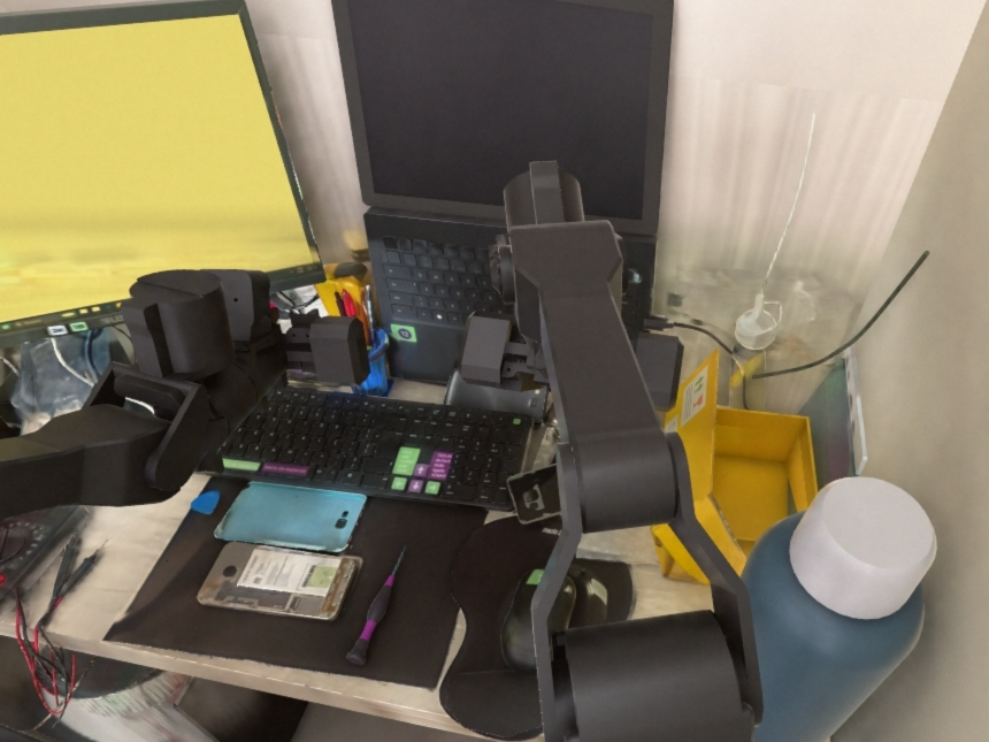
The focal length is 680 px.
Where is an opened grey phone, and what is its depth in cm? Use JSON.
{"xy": [225, 564], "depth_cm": 70.3}
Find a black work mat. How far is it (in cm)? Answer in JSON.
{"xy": [415, 644], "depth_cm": 65.9}
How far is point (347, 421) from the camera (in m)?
0.806
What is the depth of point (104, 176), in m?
0.616
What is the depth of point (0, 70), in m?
0.543
